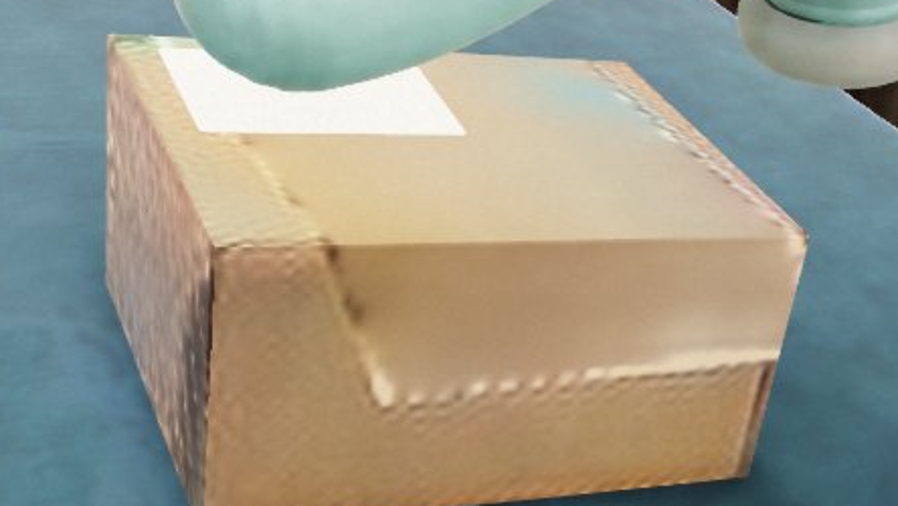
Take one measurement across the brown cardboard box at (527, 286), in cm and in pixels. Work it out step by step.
Real size ~ 14.2 cm
Edge pixels: (107, 283), (796, 289)
Size in the image = sqrt((796 - 107)**2 + (289 - 283)**2) = 689 px
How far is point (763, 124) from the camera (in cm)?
51.3
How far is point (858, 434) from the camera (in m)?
0.354
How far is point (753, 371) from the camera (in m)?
0.312
